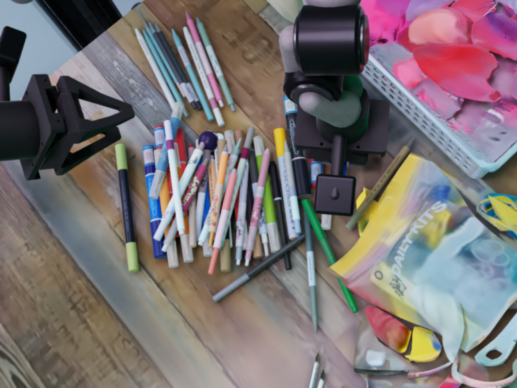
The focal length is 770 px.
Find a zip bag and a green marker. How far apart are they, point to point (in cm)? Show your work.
Zip bag: pixel (464, 296), depth: about 87.2 cm
Green marker: pixel (316, 222), depth: about 94.6 cm
Difference across the image: about 18.6 cm
Depth difference = 94.6 - 87.2 = 7.4 cm
Total distance = sqrt(difference across the image^2 + depth difference^2) = sqrt(18.6^2 + 7.4^2) = 20.0 cm
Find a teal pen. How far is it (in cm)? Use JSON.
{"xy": [147, 28], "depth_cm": 105.0}
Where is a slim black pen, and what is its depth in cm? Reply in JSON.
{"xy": [275, 184], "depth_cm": 97.1}
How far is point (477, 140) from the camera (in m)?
0.929
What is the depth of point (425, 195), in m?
0.919
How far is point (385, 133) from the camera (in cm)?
84.6
